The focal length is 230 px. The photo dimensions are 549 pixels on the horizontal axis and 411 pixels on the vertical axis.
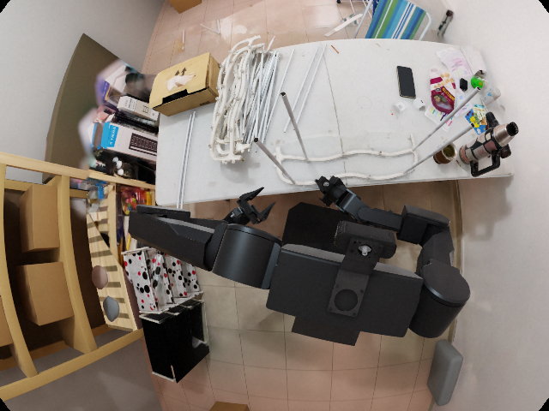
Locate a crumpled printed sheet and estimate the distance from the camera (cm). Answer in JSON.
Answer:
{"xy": [461, 67], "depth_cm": 74.8}

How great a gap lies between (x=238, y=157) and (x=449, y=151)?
2.694ft

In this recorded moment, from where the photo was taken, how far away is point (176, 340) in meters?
1.304

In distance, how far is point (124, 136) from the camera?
1493 millimetres

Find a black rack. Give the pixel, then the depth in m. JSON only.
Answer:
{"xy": [186, 342], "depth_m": 1.410}

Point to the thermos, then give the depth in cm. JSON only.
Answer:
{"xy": [488, 147], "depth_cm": 54.5}

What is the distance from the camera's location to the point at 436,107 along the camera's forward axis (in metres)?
0.782

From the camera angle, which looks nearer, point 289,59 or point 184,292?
point 289,59

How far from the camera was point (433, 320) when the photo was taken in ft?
1.028

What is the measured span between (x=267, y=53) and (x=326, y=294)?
107.9 cm

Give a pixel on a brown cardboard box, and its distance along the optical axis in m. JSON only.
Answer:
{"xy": [202, 70], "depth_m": 0.889}

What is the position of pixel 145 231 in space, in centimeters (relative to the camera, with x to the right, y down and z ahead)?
(-34.1, 6.9, 54.2)

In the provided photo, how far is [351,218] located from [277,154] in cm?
65.0

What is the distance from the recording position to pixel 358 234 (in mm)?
309

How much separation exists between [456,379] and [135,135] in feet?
10.174

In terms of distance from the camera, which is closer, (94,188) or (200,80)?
(200,80)

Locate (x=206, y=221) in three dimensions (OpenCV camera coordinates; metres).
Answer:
(-0.219, 0.051, 0.719)

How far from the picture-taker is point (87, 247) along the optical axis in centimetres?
139.8

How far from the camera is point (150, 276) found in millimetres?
1268

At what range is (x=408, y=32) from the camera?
99.7cm

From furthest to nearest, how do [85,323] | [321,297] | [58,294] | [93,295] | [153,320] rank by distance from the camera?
[93,295] > [153,320] > [85,323] > [58,294] > [321,297]

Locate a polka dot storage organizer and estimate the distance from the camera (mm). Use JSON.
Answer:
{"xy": [166, 291], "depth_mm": 1414}
